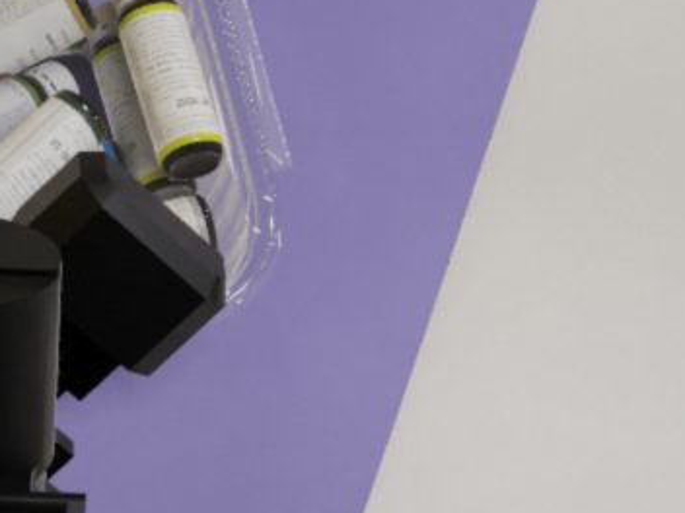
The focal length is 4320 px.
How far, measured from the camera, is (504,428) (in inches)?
59.04

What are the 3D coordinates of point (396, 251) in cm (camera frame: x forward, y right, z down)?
(152.6, 1.9, -0.2)

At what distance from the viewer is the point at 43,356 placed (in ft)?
3.900

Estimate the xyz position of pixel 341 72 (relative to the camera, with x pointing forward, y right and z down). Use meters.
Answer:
(1.558, 0.000, -0.066)

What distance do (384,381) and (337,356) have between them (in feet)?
0.061

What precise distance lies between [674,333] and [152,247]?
0.293 metres

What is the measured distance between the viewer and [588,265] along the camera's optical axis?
1.531 m

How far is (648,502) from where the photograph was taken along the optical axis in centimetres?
149.1

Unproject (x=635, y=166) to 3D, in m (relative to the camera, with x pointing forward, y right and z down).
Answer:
(1.551, 0.105, -0.033)

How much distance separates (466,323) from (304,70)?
11.4cm

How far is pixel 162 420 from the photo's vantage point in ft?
4.889

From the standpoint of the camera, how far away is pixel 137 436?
1487 mm

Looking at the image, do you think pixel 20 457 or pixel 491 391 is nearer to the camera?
pixel 20 457

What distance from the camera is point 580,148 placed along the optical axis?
5.093 ft

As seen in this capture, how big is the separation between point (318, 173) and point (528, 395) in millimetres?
112

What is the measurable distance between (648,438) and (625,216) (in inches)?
3.43

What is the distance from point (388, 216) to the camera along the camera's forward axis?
60.34 inches

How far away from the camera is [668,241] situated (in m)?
1.538
